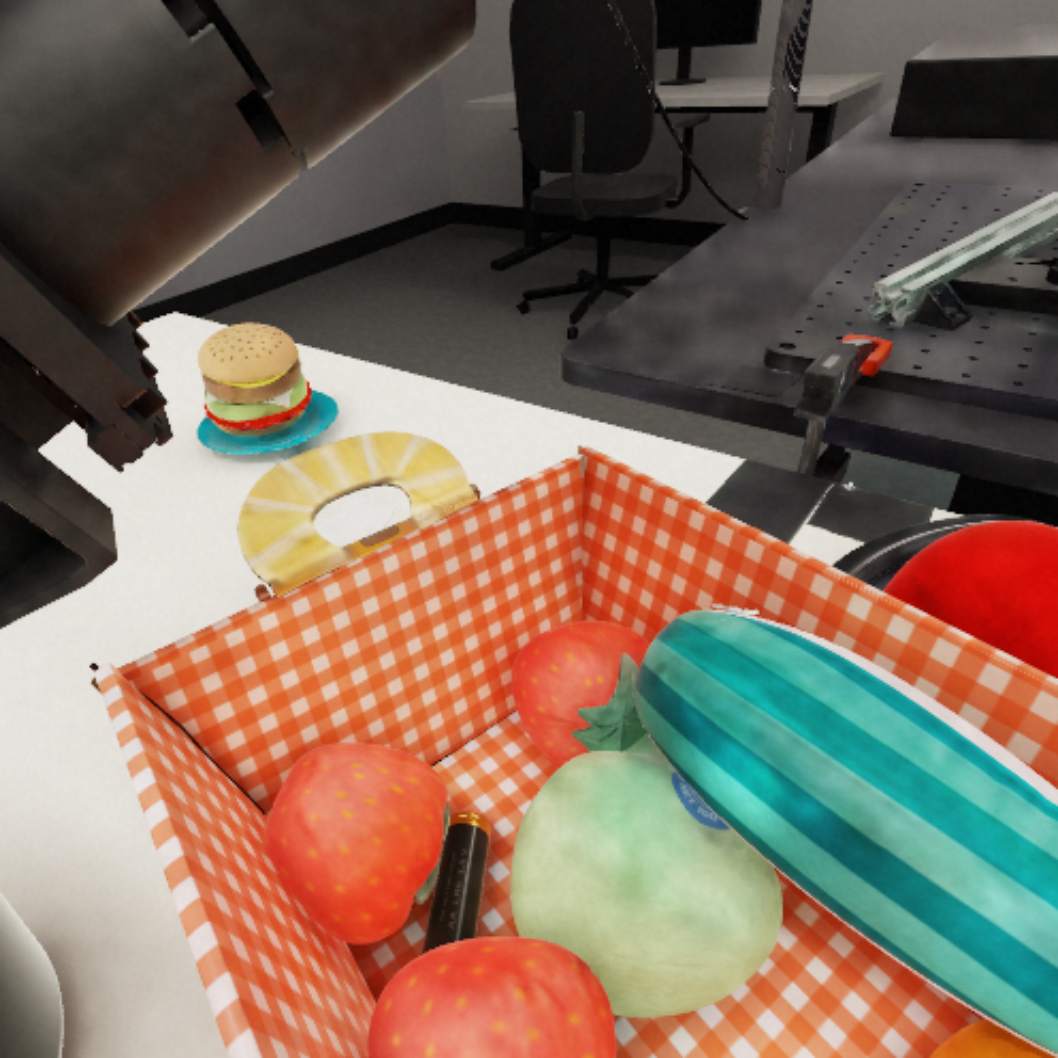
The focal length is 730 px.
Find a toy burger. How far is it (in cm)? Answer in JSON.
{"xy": [261, 378], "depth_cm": 48.0}
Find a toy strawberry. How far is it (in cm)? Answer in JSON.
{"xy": [323, 828], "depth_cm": 19.4}
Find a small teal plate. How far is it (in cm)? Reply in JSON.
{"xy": [316, 421], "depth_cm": 51.8}
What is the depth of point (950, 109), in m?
0.93
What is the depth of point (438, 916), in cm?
20.6
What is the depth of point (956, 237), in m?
0.61
